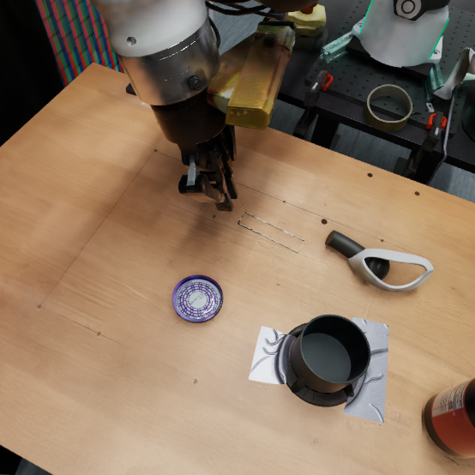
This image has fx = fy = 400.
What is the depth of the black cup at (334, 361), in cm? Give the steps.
True size ~ 16.6 cm
Edge pixels: (257, 342), (386, 374)
Size in the image = sqrt((386 - 257)**2 + (374 - 342)**2) = 133 px
Depth = focal length * true size / size in the image = 400 * 16.6 / 133 = 49.9 cm
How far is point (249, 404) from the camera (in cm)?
47.4
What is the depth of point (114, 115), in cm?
70.5
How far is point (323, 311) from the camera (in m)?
0.54
